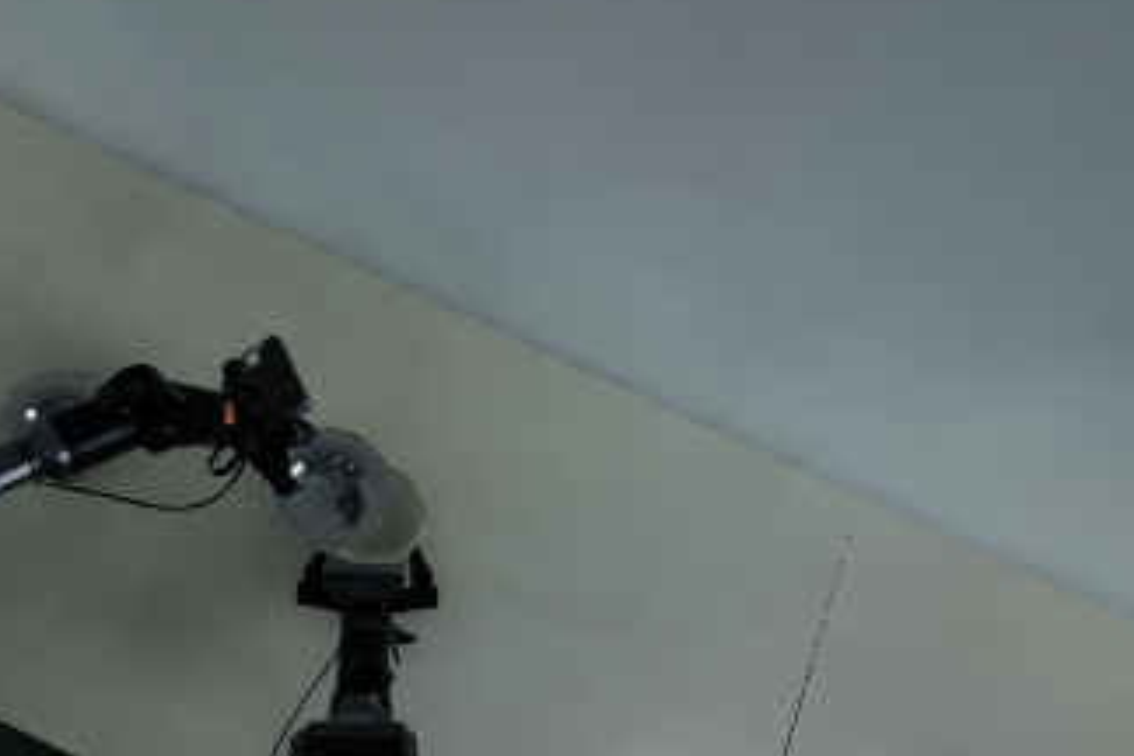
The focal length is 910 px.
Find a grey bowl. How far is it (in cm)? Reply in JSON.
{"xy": [330, 467], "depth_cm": 107.0}
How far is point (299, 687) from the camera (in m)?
1.067
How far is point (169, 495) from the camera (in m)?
1.122
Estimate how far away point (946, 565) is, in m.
1.244
